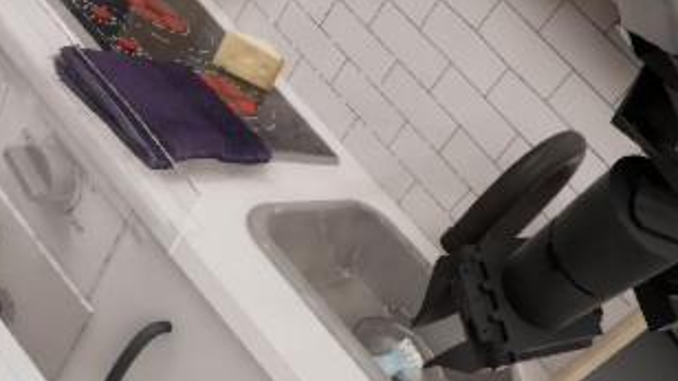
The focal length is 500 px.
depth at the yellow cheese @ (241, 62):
56.4 cm
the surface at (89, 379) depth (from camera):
42.7 cm
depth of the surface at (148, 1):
58.6 cm
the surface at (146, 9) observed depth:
56.6 cm
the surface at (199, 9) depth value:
65.1 cm
